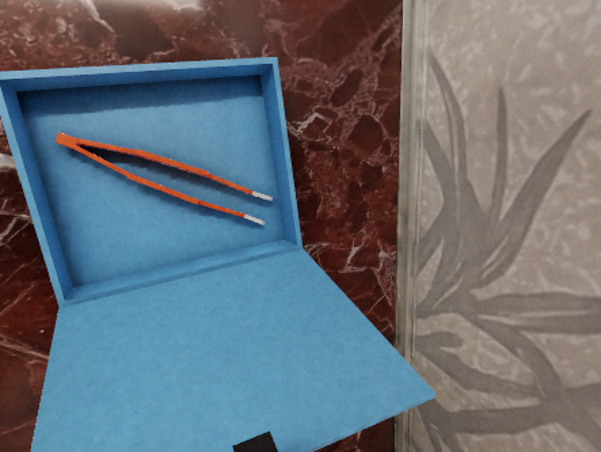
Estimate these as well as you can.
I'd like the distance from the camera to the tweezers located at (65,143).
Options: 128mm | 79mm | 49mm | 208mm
208mm
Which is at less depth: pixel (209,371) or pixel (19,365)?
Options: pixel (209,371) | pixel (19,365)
pixel (209,371)
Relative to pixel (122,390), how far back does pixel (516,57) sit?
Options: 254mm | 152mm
152mm
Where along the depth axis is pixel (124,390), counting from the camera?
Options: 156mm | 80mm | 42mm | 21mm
156mm
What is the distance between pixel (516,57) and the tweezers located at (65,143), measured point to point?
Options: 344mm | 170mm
344mm
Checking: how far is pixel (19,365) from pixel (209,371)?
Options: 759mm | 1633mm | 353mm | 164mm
164mm
